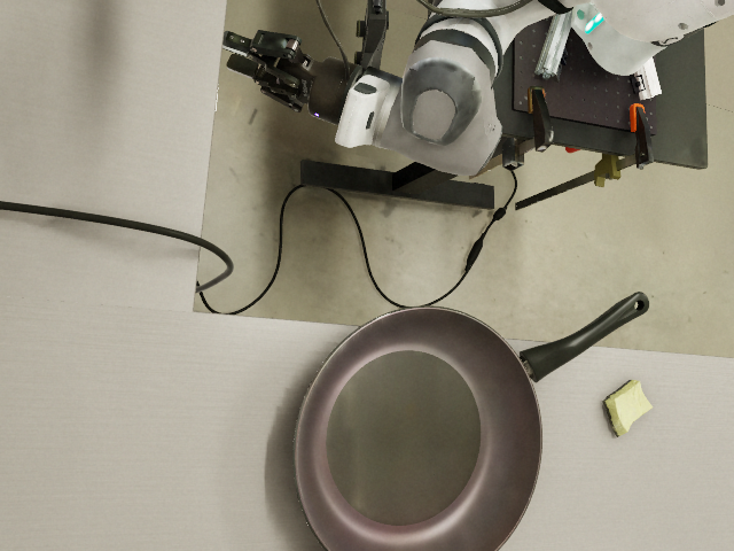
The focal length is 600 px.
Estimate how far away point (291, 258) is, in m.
1.648
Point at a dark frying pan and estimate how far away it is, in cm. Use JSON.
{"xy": [427, 414], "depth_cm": 73.6}
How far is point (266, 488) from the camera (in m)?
0.661
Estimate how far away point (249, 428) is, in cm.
65.9
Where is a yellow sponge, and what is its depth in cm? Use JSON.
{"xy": [623, 416], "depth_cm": 83.4}
